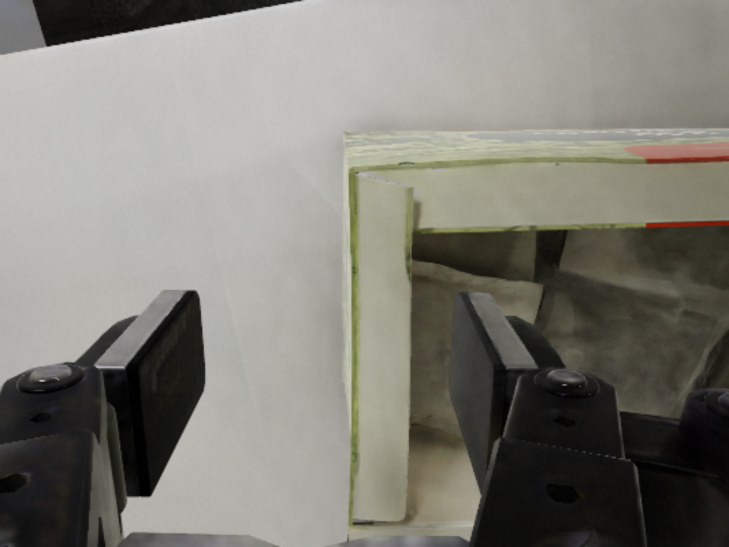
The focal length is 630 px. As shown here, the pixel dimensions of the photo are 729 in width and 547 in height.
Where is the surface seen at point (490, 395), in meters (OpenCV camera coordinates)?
(0.018, 0.017, 0.089)

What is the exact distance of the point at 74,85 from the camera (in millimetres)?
289

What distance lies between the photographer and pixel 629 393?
274 mm

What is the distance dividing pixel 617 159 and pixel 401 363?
0.091 metres

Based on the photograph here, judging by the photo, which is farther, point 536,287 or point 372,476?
point 536,287

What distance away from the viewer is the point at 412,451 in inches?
10.76

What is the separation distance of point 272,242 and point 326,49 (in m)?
0.096

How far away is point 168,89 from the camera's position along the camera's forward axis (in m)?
0.292

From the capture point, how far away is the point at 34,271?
1.038 feet

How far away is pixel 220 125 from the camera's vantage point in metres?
0.298

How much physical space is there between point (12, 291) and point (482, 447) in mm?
300

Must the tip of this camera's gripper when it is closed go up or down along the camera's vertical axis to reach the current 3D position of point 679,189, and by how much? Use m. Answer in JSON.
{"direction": "up", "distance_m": 0.038}

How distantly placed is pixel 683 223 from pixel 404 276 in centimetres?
8.6

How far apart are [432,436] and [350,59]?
6.97 inches

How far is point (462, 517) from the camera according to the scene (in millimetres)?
234

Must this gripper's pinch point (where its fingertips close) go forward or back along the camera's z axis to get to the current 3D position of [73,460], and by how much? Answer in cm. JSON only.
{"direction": "back", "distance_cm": 7.5}

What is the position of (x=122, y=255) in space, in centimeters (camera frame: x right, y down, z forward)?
(-12.2, -0.9, 31.6)

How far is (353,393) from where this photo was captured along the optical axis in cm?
21.0

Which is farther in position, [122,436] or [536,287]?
[536,287]

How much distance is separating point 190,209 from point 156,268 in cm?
3.6

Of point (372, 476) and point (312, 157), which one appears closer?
point (372, 476)

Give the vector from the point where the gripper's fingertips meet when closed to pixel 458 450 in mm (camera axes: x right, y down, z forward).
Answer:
(49, 65, 147)

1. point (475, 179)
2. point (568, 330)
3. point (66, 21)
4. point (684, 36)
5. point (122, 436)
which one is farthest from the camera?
point (66, 21)

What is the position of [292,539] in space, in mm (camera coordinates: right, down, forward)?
(-43, 159, 376)

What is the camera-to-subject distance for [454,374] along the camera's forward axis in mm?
120

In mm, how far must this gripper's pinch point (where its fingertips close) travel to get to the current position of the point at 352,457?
105

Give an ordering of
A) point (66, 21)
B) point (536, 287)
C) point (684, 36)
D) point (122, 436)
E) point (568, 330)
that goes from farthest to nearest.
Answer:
point (66, 21) > point (684, 36) > point (568, 330) > point (536, 287) > point (122, 436)
